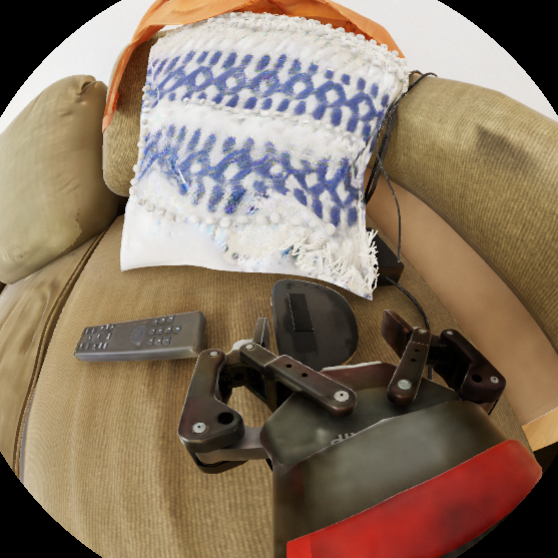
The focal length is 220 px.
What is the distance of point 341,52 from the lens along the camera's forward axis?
17.8cm

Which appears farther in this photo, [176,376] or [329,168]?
[329,168]

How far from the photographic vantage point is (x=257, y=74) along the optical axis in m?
0.201

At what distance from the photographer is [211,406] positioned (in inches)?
2.83

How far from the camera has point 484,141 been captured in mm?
117

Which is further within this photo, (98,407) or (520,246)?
(98,407)

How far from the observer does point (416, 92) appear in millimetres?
194

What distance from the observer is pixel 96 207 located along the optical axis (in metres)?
0.365

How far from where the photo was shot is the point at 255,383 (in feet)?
0.374

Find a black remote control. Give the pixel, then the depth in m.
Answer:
(179, 336), 0.182 m

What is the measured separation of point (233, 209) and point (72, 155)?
42.0 cm

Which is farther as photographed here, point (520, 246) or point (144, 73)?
point (144, 73)

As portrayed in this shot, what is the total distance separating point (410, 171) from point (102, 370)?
461mm

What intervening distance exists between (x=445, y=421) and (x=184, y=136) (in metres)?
0.295

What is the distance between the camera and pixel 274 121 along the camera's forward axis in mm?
207

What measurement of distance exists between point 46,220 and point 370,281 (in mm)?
571

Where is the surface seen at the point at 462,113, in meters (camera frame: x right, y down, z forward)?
(0.192, -0.176, 0.132)

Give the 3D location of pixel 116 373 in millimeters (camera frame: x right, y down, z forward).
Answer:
(-168, 96, 175)
